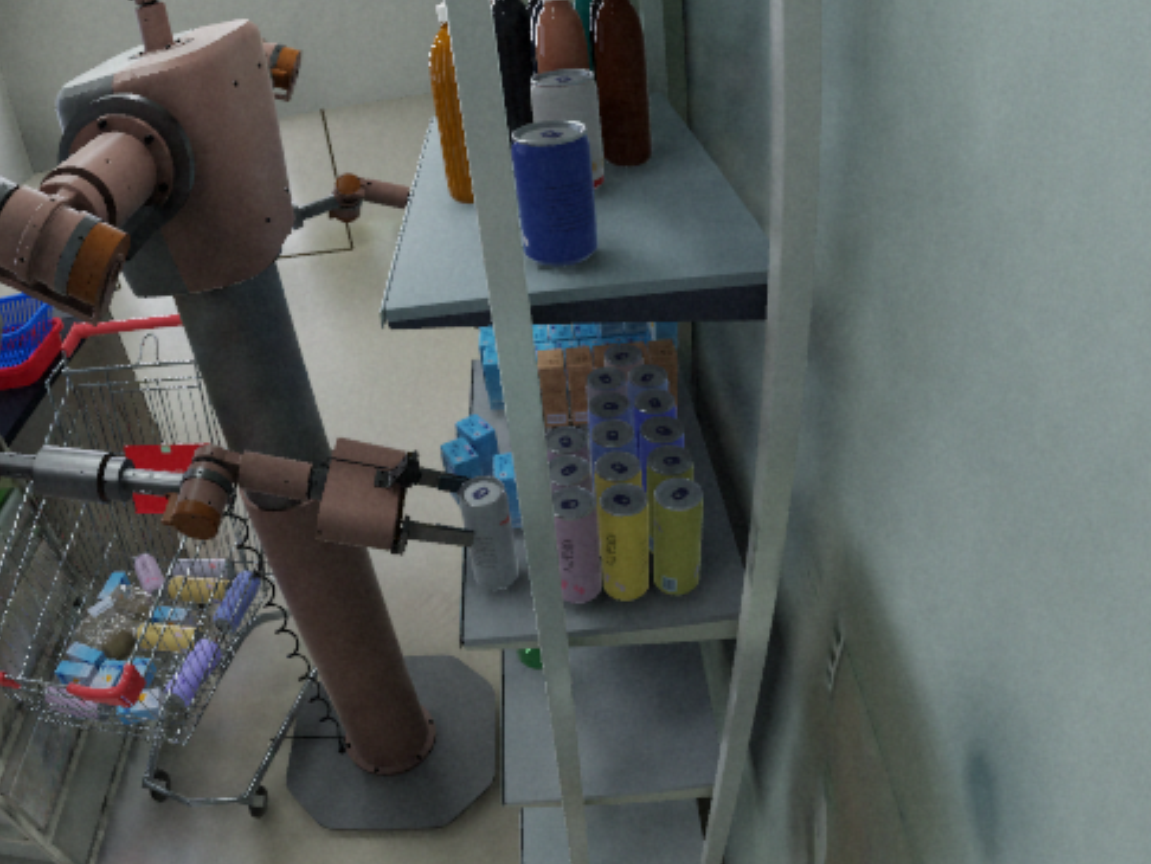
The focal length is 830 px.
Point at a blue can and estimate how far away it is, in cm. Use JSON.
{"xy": [541, 150], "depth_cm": 63.9}
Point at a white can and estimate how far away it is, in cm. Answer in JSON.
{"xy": [493, 533], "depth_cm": 92.6}
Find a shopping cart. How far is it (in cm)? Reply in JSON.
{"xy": [162, 789], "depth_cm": 163.1}
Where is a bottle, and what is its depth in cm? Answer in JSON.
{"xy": [624, 24], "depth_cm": 79.4}
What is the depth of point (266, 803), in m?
1.68
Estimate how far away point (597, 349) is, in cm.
119.9
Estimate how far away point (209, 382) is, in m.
1.16
